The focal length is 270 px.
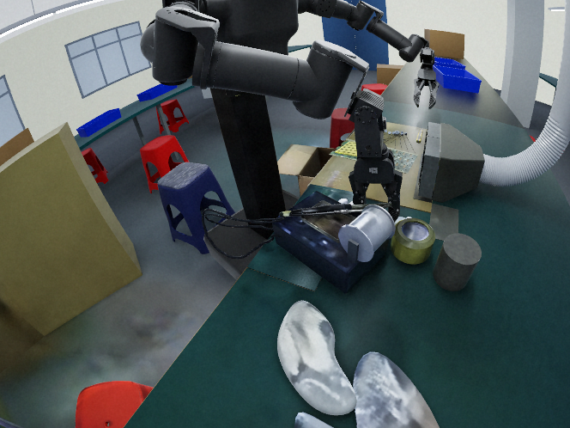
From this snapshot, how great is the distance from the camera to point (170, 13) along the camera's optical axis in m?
0.30

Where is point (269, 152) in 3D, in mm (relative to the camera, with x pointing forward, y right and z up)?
(1091, -65, 253)

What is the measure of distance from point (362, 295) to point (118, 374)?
4.486 ft

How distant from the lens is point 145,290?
58.66 inches

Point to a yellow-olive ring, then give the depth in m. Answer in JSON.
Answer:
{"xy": [422, 234], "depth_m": 0.488}

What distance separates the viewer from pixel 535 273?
15.82 inches

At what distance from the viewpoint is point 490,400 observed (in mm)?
259

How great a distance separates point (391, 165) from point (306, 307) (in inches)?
11.27

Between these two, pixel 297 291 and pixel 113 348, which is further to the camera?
pixel 113 348

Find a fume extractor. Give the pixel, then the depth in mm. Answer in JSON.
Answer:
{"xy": [445, 145], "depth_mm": 597}

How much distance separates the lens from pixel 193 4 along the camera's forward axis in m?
0.47

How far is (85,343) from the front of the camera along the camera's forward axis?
1.20 m

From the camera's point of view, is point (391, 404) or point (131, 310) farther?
point (131, 310)

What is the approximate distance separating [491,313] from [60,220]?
1778 millimetres

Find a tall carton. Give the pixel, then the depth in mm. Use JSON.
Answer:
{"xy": [4, 221], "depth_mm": 879}

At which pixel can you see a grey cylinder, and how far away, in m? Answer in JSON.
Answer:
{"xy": [463, 260], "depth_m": 0.388}

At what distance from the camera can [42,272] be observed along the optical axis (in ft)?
3.68

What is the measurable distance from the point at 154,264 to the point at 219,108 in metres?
1.20

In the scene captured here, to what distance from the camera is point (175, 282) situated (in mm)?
1520

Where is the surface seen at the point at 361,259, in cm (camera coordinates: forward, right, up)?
(42.4, 12.6, -7.3)
